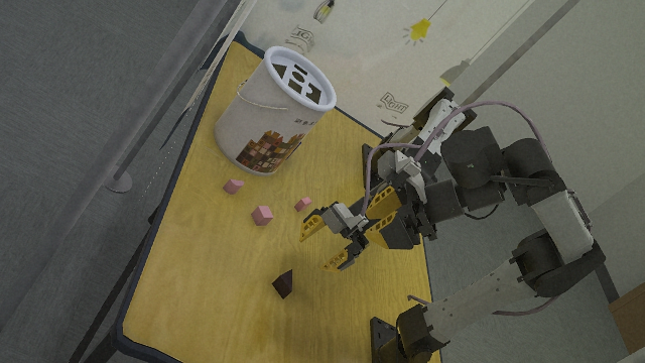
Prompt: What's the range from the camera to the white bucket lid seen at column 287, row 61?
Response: Around 1.37 m

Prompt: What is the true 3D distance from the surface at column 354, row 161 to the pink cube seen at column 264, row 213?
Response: Around 0.49 m

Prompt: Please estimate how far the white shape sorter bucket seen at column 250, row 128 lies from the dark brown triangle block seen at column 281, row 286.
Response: Around 0.34 m

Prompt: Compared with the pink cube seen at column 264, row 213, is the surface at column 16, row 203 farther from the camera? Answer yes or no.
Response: Yes

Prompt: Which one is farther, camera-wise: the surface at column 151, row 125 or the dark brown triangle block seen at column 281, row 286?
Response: The surface at column 151, row 125

